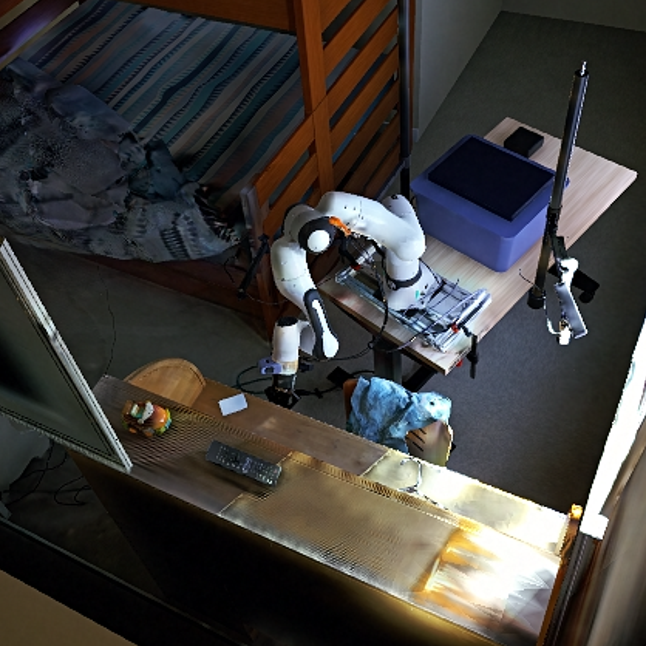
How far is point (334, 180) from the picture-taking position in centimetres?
355.8

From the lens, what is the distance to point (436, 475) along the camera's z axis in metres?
2.277

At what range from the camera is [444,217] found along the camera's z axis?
2.784 metres

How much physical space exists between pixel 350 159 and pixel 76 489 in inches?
76.91

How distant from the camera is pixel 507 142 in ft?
10.344

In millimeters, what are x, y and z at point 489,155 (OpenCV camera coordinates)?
(606, -612, 2813)

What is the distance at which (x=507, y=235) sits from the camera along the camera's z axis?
260.8 cm

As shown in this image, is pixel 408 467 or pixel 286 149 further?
pixel 286 149

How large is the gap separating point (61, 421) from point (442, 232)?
5.414 ft

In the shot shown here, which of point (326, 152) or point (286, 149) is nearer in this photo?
point (286, 149)

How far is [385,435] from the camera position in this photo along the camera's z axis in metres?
2.418

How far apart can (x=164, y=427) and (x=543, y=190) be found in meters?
1.592

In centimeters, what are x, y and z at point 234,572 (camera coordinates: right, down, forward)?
(-24.8, 69.7, 209.7)

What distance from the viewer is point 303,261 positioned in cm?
234.4

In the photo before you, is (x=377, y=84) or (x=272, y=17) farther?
(x=377, y=84)

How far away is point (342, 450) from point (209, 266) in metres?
1.359

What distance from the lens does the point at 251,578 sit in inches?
81.22

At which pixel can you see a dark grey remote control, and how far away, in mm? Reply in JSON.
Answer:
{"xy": [229, 462], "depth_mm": 1847}
